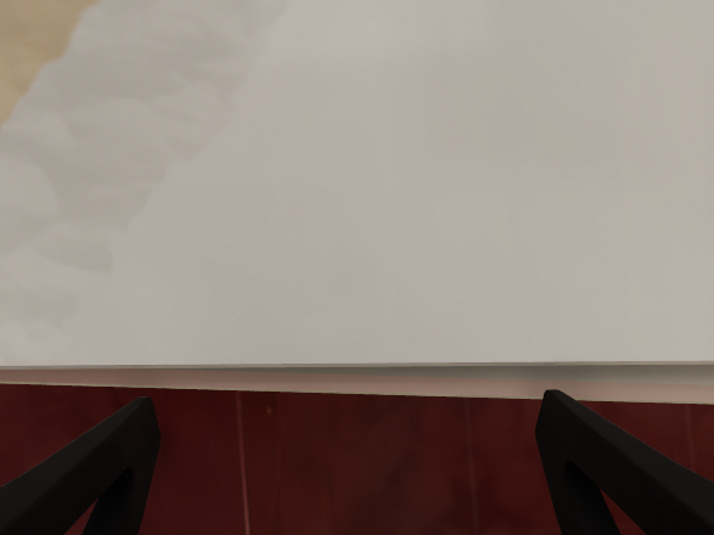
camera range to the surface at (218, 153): 11.3 centimeters
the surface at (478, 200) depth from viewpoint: 11.4 centimeters
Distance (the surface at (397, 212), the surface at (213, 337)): 5.1 centimeters
